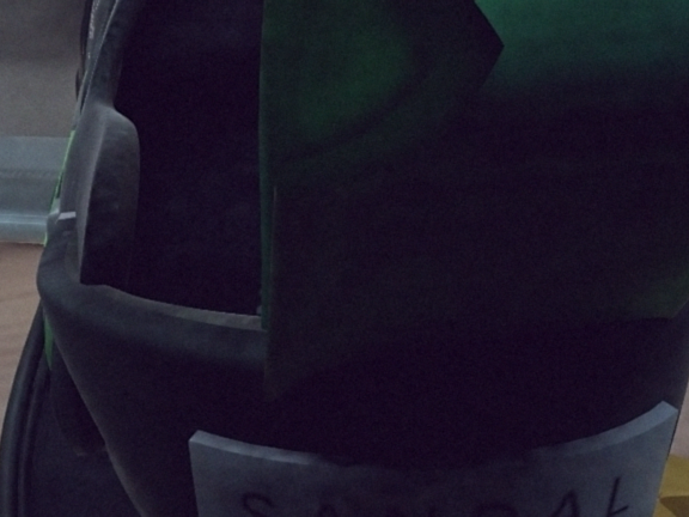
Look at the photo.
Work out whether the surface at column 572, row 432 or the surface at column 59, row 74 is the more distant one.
the surface at column 59, row 74
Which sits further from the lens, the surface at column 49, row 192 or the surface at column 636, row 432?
the surface at column 49, row 192
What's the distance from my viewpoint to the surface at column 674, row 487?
73 mm
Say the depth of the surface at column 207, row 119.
117 mm
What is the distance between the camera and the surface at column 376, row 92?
23 mm
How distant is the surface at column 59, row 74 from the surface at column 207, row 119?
131 mm
